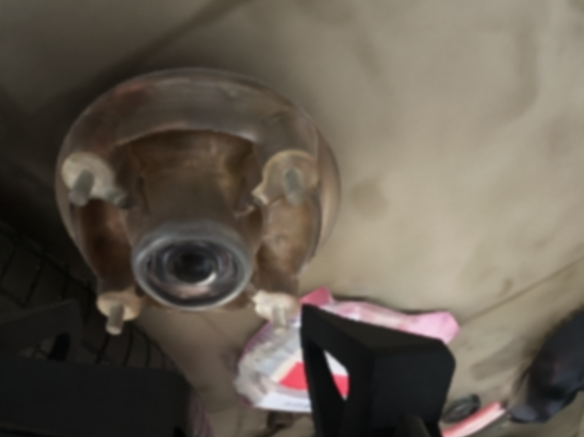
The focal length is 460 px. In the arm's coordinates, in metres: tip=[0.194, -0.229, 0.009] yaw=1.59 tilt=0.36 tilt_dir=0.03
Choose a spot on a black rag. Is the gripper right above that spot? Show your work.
Black rag: at (569, 353)
Where the gripper would land: (198, 187)
Error right in the image ≈ 0.317 m
Error up in the image ≈ -0.172 m
Image right, in the arm's axes = (cos(yaw), sin(yaw)) = (cos(1.59), sin(1.59)) = (-0.019, 1.000)
Image up, in the arm's axes = (-sin(yaw), cos(yaw)) = (-1.000, -0.019)
Move = error right * image right + error up * image up = 0.317 * (-0.019, 1.000) + (-0.172) * (-1.000, -0.019) = (0.166, 0.320) m
Target = tip + move = (0.194, -0.229) + (0.166, 0.320) = (0.360, 0.091) m
Distance to move = sqrt(0.166^2 + 0.320^2) = 0.360 m
Lined up (within 0.02 m)? 0.360 >= 0.02, so no
